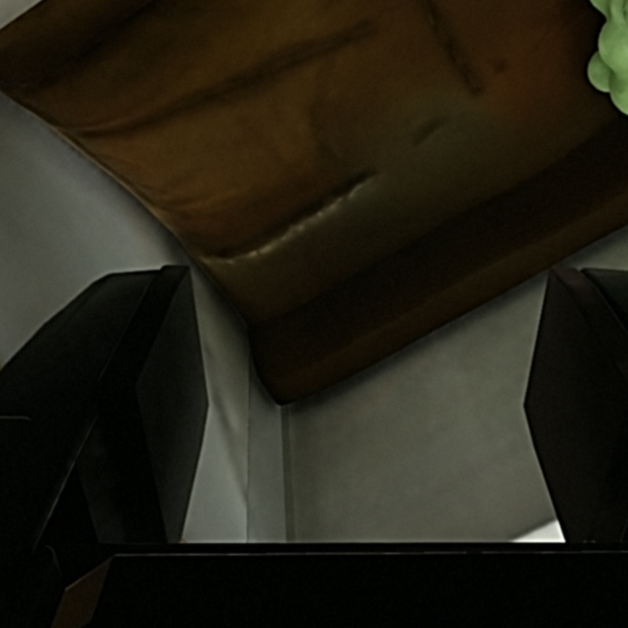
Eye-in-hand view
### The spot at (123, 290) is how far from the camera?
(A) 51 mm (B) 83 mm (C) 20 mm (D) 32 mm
B

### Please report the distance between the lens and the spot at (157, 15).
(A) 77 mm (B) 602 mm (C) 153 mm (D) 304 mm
C

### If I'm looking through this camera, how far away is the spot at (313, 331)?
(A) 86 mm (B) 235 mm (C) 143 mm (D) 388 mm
B

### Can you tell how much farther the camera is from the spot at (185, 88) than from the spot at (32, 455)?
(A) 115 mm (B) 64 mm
A

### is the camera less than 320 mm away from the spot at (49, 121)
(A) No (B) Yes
B

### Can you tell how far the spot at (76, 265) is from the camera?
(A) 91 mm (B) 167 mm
B

